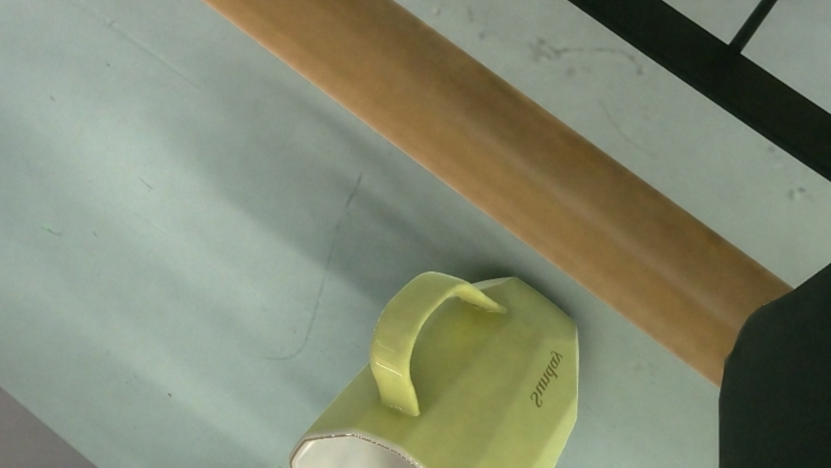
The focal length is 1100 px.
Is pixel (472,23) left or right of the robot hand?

Should be right.

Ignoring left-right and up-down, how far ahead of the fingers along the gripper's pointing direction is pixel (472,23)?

30.8 cm or so.

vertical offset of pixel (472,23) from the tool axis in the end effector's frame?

It's 2.5 cm down in the gripper's frame.

